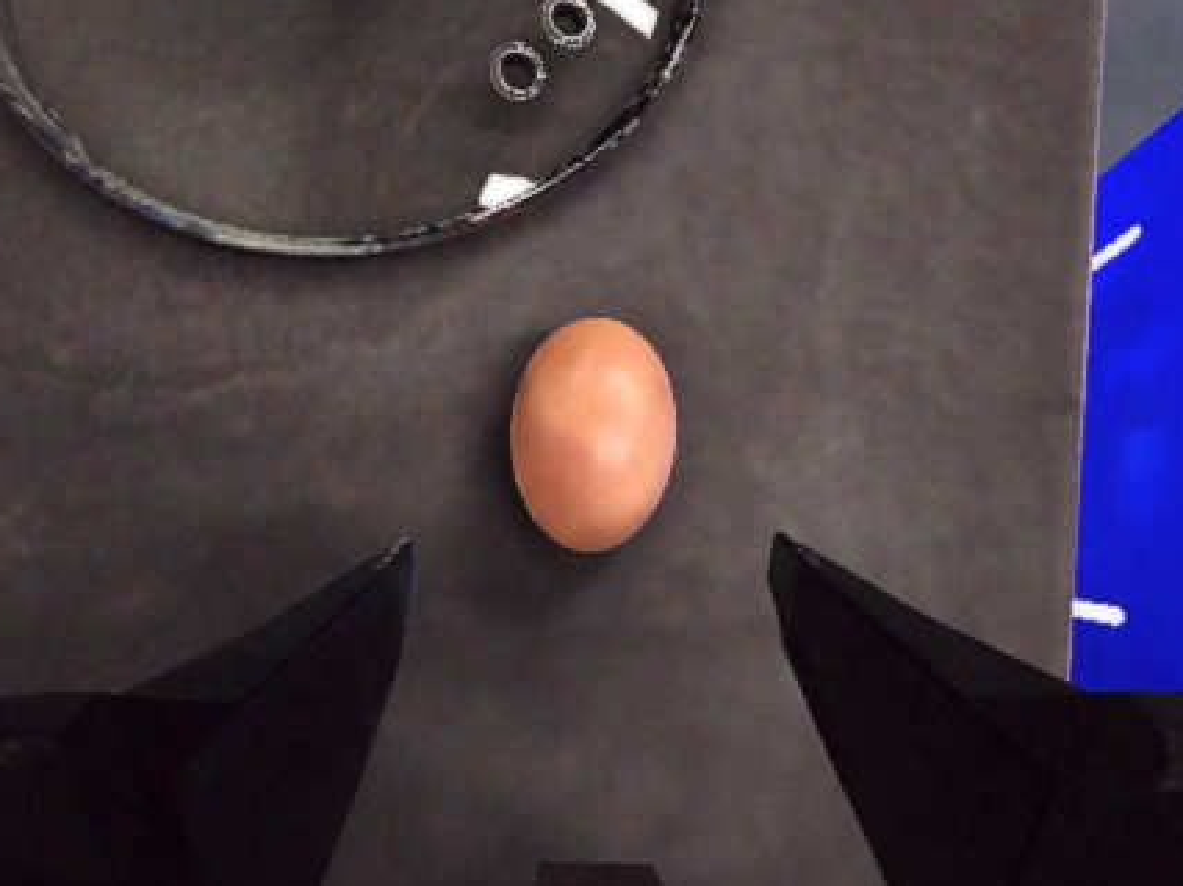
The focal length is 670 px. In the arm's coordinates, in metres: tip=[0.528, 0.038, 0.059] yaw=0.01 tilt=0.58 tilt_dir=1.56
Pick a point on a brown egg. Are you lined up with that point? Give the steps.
Brown egg: pixel (574, 444)
Going straight down, the gripper lands at: (583, 565)
Offset right in the picture ≈ -0.003 m
Offset up in the picture ≈ 0.026 m
Picture right, in the arm's axes = (cos(yaw), sin(yaw)) = (cos(0.01), sin(0.01)) = (1.000, 0.010)
Picture up, in the arm's axes = (-sin(yaw), cos(yaw)) = (-0.010, 1.000)
Move = offset right · picture right + offset up · picture up = -0.003 · (1.000, 0.010) + 0.026 · (-0.010, 1.000) = (-0.003, 0.026) m
Target = tip + move = (0.528, 0.038) + (-0.003, 0.026) = (0.525, 0.064) m
Length of the move = √((-0.003)² + 0.026²) = 0.026 m
Lined up (within 0.02 m)? 0.026 ≥ 0.02, so no
